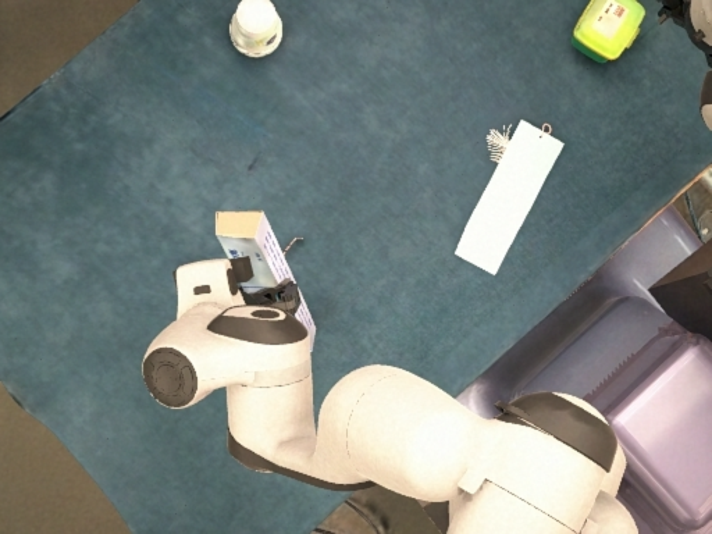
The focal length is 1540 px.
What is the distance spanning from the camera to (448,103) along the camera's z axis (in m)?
2.147

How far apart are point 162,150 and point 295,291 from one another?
0.345 m

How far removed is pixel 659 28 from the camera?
7.136ft

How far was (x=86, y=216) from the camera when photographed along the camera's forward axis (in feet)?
6.900

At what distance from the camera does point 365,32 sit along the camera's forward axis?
2.149 meters

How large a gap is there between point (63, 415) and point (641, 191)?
2.801 ft

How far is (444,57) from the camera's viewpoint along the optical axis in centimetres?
215.3

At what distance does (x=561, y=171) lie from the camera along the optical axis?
2.148 m

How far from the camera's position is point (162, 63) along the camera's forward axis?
2.128 m

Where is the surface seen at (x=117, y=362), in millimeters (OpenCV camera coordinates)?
(-323, 129, 2088)

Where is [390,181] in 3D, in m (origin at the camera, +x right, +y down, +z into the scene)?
(0.047, -0.118, 2.133)

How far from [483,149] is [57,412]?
2.247ft

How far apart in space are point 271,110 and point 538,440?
864mm

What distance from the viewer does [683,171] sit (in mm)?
2159
